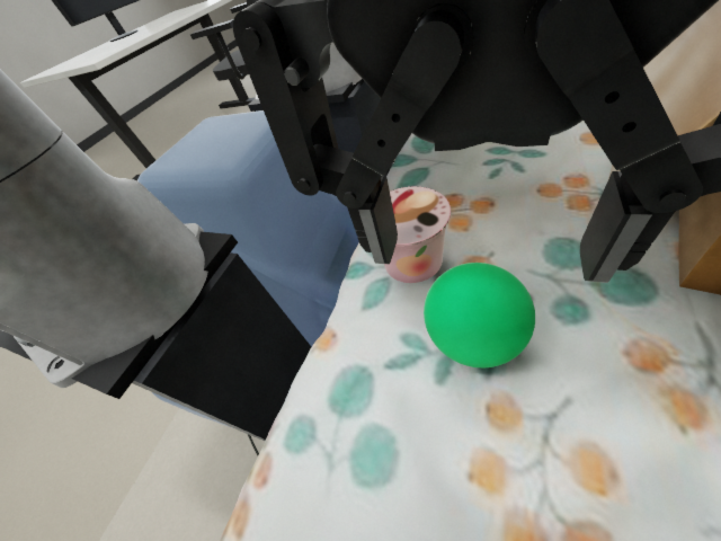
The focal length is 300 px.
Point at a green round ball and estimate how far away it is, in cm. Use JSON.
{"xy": [466, 309], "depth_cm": 15.2}
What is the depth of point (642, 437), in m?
0.148
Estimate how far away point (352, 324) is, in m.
0.228
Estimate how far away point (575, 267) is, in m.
0.215
